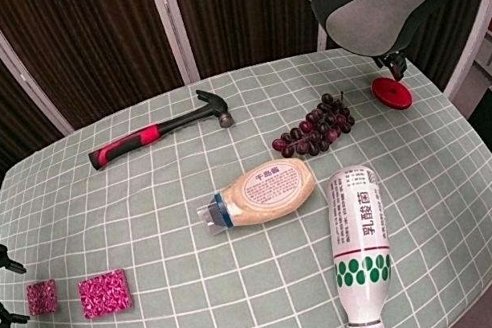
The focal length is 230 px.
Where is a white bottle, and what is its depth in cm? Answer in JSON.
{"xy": [372, 254], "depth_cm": 18.8}
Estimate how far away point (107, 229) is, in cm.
31.7
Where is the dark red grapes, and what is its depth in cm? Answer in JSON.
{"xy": [315, 124], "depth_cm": 35.1}
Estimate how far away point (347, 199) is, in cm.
22.9
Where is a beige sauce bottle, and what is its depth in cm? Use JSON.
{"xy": [286, 187], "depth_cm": 27.0}
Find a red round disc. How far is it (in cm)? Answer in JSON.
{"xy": [399, 92], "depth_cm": 37.4}
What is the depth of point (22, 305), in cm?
24.2
